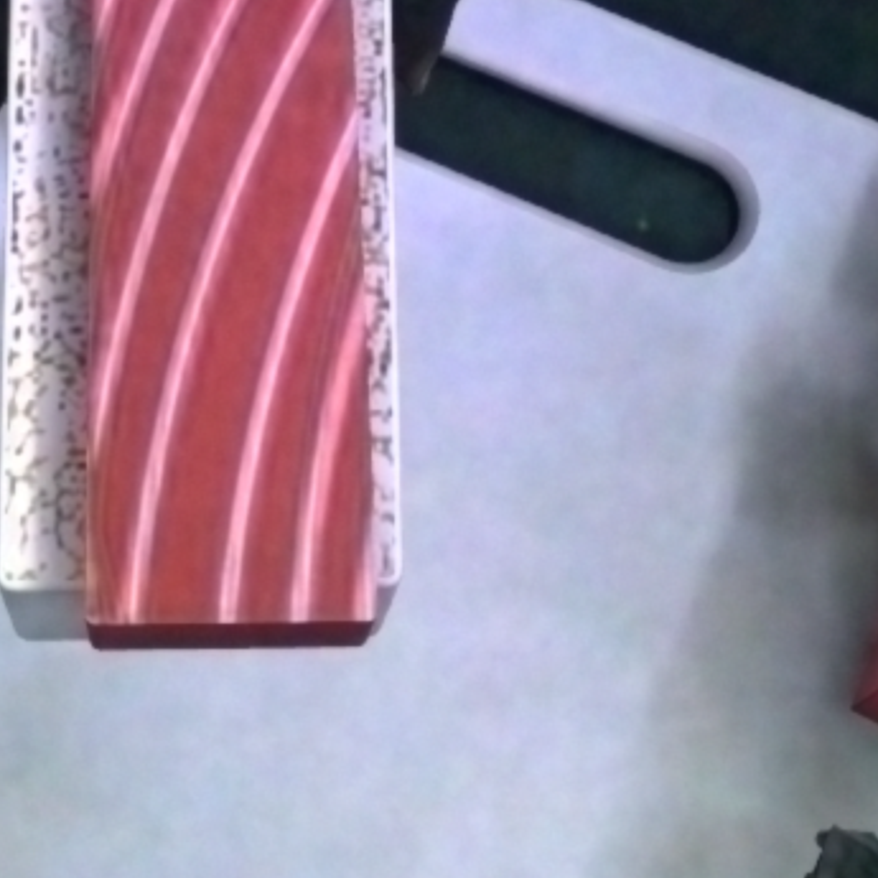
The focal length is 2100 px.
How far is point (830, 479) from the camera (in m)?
0.362
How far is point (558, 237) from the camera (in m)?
0.379
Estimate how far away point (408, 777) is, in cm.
34.1
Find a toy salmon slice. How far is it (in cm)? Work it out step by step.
Position in the image: (232, 194)
Opposite edges: (89, 235), (360, 235)
Span in the image = 360 − 89 = 271 px
Real span ≈ 2.3 cm
Depth = focal length × real span / span in the image = 2100 × 2.3 / 271 = 17.8 cm
